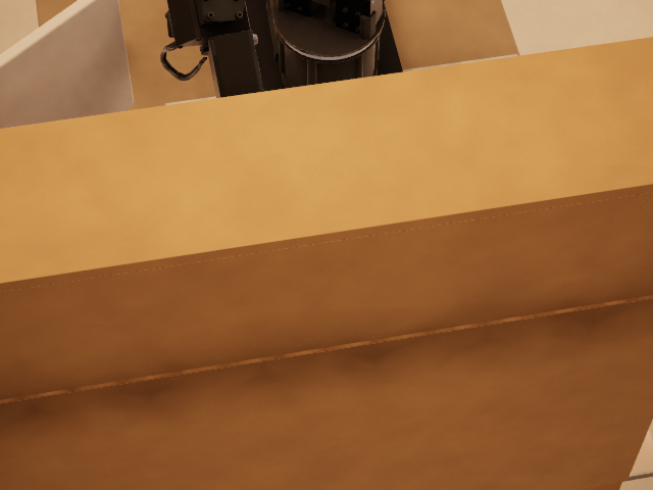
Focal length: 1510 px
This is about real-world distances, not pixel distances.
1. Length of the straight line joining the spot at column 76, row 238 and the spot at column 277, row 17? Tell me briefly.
Just about 51.4cm.
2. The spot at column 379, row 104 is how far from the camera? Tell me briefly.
93.1cm, roughly.
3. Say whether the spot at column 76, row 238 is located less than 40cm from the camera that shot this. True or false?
False.
